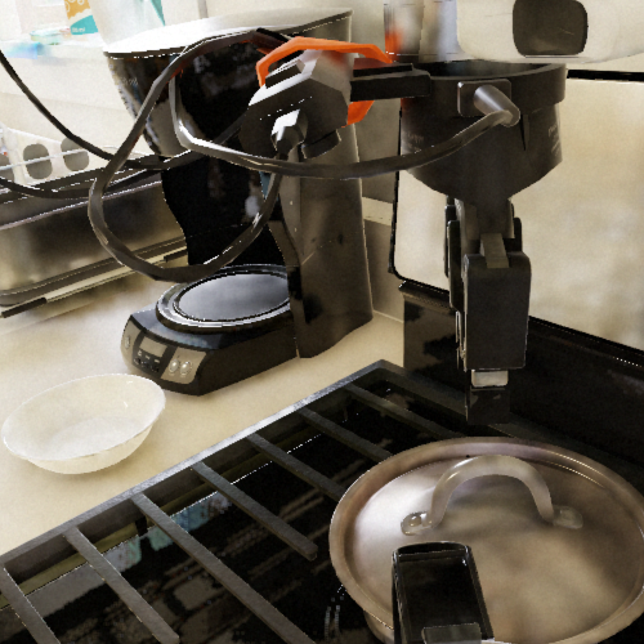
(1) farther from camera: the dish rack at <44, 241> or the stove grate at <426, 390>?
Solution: dish rack
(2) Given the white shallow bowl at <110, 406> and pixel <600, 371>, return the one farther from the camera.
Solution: white shallow bowl at <110, 406>
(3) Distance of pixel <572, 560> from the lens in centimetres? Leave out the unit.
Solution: 44.4
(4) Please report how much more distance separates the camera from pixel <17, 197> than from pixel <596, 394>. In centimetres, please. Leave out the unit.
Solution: 33.9
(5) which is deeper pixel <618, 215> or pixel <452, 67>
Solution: pixel <618, 215>
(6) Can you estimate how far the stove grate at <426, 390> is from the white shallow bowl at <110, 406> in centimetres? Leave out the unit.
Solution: 29.1
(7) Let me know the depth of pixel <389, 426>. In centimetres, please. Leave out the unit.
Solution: 67.8
